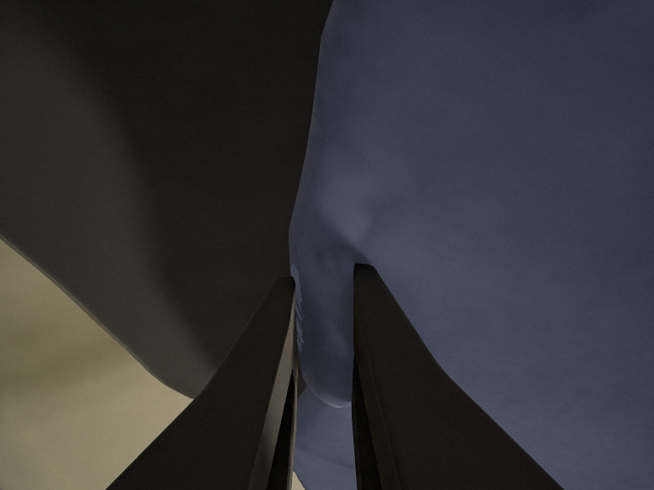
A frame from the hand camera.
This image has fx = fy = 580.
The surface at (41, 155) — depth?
Looks like 0.159 meters.
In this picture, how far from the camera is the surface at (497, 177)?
Estimated at 0.075 meters.
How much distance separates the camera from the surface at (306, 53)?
Somewhere near 0.158 meters.
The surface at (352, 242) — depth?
It's roughly 0.089 meters from the lens.
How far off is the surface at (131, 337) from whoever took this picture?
About 0.261 meters.
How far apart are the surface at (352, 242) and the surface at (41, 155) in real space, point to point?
Roughly 0.111 meters.
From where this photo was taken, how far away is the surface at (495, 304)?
Estimated at 0.091 meters.
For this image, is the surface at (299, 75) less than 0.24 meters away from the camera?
Yes
